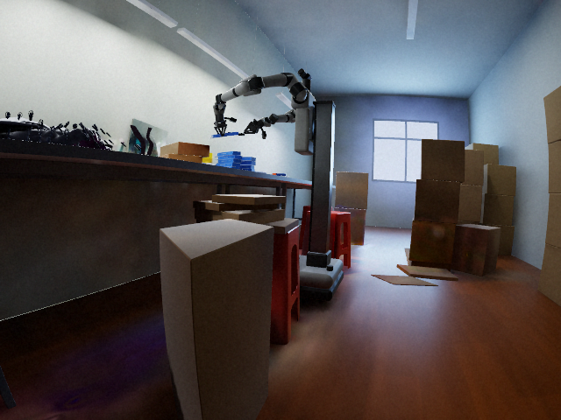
Range to the brown cardboard box at (430, 242)? Answer: 92.5 in.
At what distance from the camera does the point at (42, 85) appear? Answer: 40.7 in.
For this image, is the camera closer to the point at (3, 90) or not, when compared with the point at (116, 115)? Answer: Yes.
For this image, determine the depth of the point at (234, 379). Answer: 20.8 in.
How far into the scene is the point at (152, 125), counting from the camera? Answer: 74.1 in.
Depth of the point at (51, 63) from the viewer? Answer: 41.3 in.
How much distance separates the camera from the point at (54, 114)? Answer: 45.1 in.
